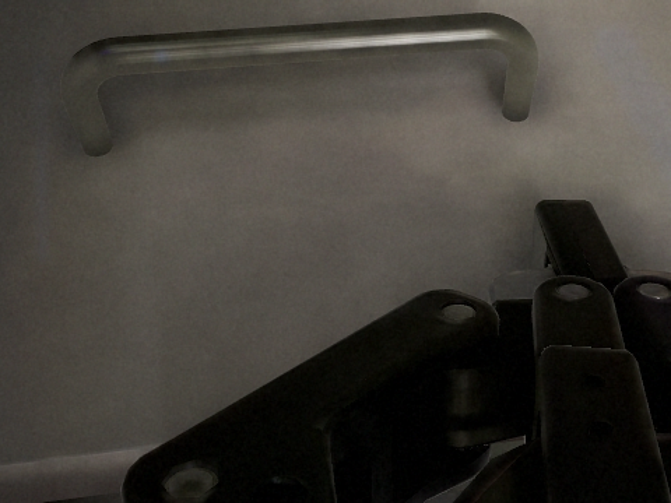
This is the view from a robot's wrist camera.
> to point at pixel (291, 55) how must the gripper move in left right and up down
Answer in a sentence.
For a straight-on approach to pixel (291, 55), shift the end effector 5.6 centimetres to the left and 3.3 centimetres up.
> Measured only along the gripper's pointing direction, how far away from the fingertips is pixel (167, 48)? Answer in a sentence.
The forward distance from the fingertips along the tool axis to pixel (167, 48) is 2.1 centimetres.
> How much space is there between your fingertips and pixel (9, 3)? Tell me briefly.
Distance from the fingertips to pixel (9, 3): 16.6 centimetres.
